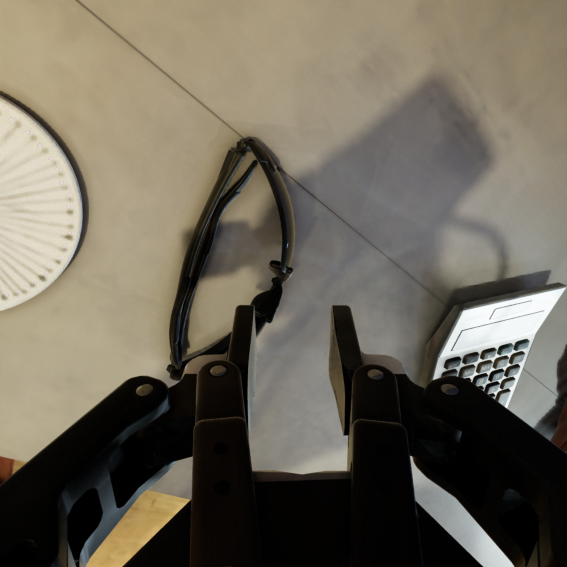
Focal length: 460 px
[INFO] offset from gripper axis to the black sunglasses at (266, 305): 13 mm to the left / 32 mm down
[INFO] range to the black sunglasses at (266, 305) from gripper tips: 80 mm
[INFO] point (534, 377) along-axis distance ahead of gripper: 204 mm
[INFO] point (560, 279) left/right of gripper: right
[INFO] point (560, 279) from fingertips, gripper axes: 229 mm to the right / 80 mm down / 201 mm forward
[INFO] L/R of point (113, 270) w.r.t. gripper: left
